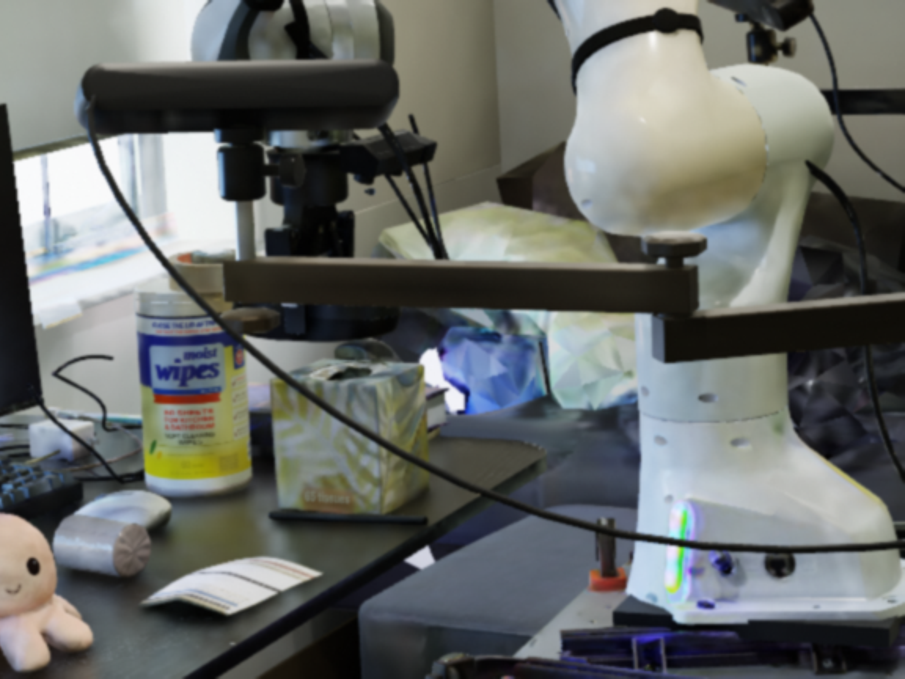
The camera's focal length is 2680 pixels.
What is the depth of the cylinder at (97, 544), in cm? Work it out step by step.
True span ~ 9.0 cm
Endpoints: (53, 538), (150, 553)
Apparent span = sqrt((150 - 53)**2 + (553 - 538)**2) = 98 px
Distance = focal length * true span / apparent span = 2680 * 9.0 / 98 = 246.1 cm
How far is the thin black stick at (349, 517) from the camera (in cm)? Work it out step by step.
True span ~ 16.0 cm
Endpoints: (268, 515), (428, 520)
Apparent span = sqrt((428 - 268)**2 + (520 - 515)**2) = 160 px
Distance = focal length * true span / apparent span = 2680 * 16.0 / 160 = 268.0 cm
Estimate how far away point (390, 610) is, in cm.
328.4
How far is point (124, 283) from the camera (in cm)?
370.7
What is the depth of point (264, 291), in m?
1.451
